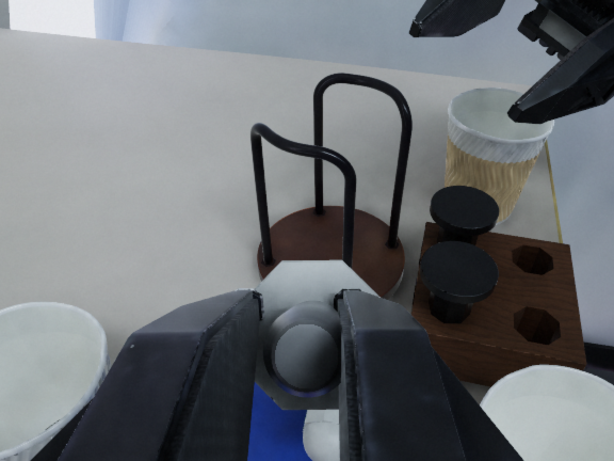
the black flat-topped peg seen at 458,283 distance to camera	0.26 meters
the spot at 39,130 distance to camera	0.51 meters
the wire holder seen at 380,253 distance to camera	0.37 meters
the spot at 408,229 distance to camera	0.40 meters
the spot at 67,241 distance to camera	0.40 meters
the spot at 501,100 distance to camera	0.39 meters
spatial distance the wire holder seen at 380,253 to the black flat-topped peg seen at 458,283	0.11 meters
